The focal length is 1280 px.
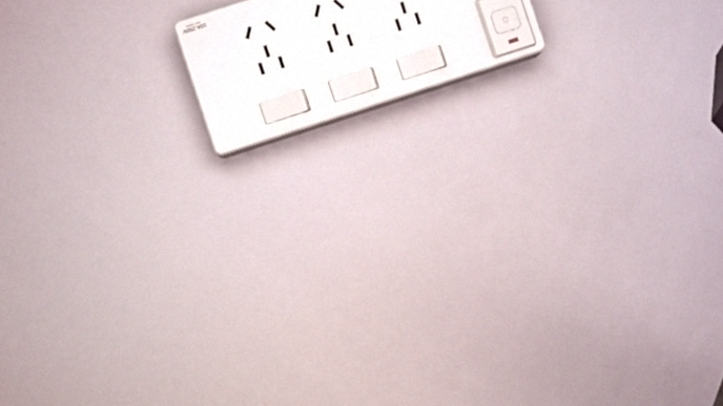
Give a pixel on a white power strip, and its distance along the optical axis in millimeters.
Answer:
(377,63), 792 millimeters

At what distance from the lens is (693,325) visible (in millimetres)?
819

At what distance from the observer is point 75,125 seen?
811 millimetres

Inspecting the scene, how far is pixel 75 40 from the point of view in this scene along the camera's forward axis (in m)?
0.813

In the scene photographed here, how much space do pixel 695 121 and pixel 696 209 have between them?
5.7 cm

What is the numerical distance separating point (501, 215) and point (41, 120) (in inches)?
11.67

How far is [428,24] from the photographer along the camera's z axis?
79.4 cm

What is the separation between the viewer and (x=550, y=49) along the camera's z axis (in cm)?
82.2

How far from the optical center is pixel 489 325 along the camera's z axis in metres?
0.816

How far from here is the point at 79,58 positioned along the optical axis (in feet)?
2.666

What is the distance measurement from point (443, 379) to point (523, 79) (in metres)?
0.199

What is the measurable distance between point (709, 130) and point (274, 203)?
0.285 meters

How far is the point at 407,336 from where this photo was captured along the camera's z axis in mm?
814

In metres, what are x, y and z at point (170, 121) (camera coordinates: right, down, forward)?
(-0.120, -0.052, 0.813)

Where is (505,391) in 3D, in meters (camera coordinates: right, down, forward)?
(0.092, 0.121, 0.815)
